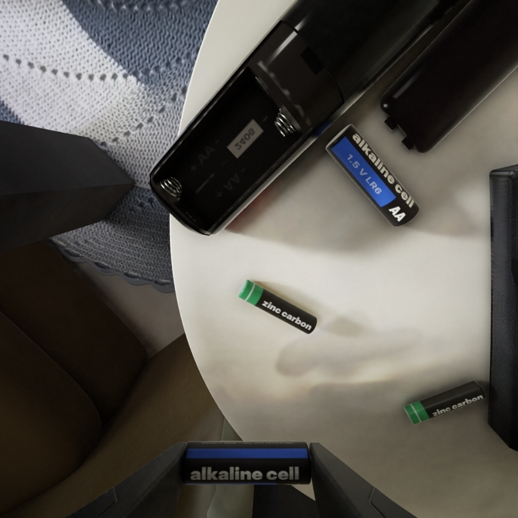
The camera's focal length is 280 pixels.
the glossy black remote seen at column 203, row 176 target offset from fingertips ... left by 20 mm, up by 114 mm, forward by 14 mm
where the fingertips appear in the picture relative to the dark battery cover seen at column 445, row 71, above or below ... below
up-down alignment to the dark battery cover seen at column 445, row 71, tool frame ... up by 154 mm
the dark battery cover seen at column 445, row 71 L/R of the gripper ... right
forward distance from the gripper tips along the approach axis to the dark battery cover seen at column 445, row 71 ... 10 mm
